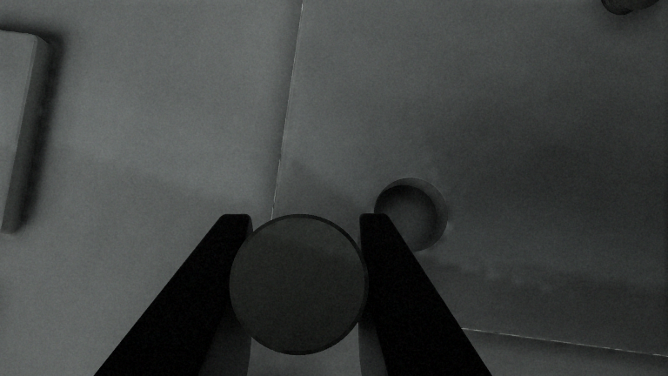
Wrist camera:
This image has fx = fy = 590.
range to the larger gray peg ... 7 centimetres
